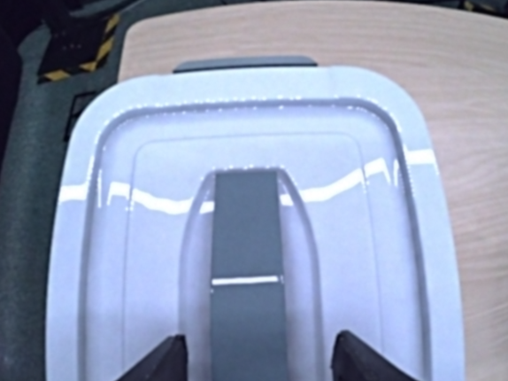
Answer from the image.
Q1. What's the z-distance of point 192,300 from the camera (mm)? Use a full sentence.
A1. The estimated depth of point 192,300 from the camera is 118 mm.

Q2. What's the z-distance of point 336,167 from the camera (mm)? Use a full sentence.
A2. The estimated depth of point 336,167 from the camera is 132 mm.

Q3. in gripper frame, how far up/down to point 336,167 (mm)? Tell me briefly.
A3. Move the gripper 41 mm up.

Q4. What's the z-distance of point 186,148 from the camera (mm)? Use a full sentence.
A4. The estimated depth of point 186,148 from the camera is 138 mm.

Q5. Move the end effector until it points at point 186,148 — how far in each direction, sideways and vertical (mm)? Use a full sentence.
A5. Relative to where the gripper currently aims, point 186,148 lies 31 mm left and 47 mm up.

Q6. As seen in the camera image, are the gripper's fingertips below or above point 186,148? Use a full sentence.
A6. In the camera image, the gripper's fingertips are below point 186,148.

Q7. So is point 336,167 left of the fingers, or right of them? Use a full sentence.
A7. The lateral correction needed for point 336,167 is to the right.

